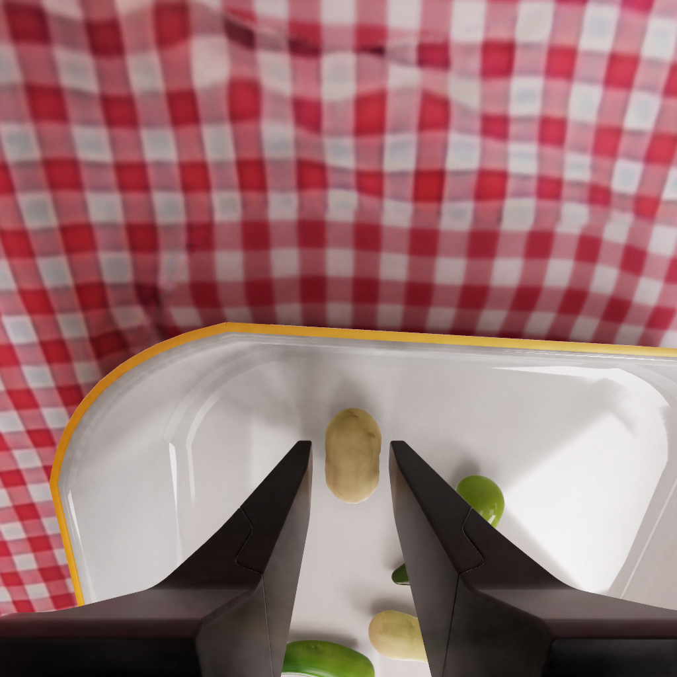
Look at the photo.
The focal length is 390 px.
Q: How much distance separates the camera from the peanut at (353,475)?
1. 6.8 cm
2. 17.4 cm
3. 27.9 cm
4. 10.9 cm
A: 4.
Q: Could you tell me how far apart the point at (590,630) and the point at (386,391) really are?
1. 7.9 cm
2. 35.4 cm
3. 16.8 cm
A: 1.
Q: what's the real distance the point at (471,420) to the peanut at (353,475)
1. 16.6 cm
2. 32.9 cm
3. 4.3 cm
4. 8.4 cm
A: 3.
Q: depth from camera for the point at (617,301)
1. 6.7 cm
2. 11.6 cm
A: 2.
Q: Could you check if the point at (386,391) is closer to the camera than 6.1 cm?
1. No
2. Yes
A: 1.
Q: what is distance of the point at (471,420) to the camera
1. 6.1 cm
2. 12.3 cm
A: 2.
Q: What distance is there between the point at (21,171) and the point at (544,221)?
1. 13.1 cm
2. 6.8 cm
A: 1.
